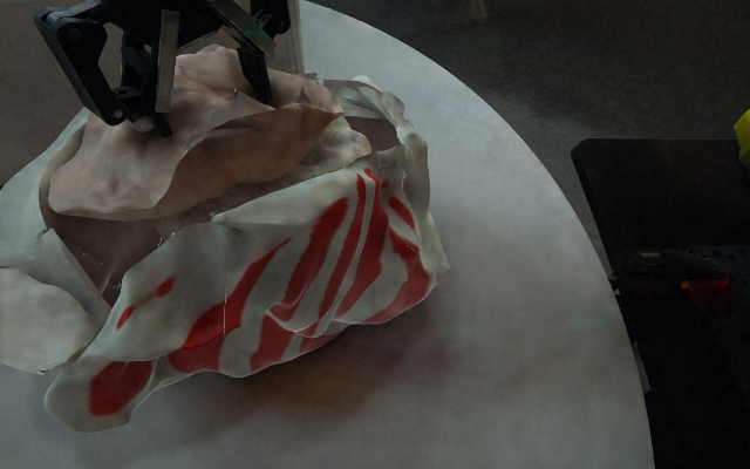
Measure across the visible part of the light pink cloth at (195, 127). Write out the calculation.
True size ≈ 18.8 cm
Edges: (51, 178), (319, 85)
Size in pixels = √((319 - 51)² + (178 - 85)²) = 284 px
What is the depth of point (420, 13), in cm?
196.9
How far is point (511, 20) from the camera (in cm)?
198.3
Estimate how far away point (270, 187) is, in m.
0.359
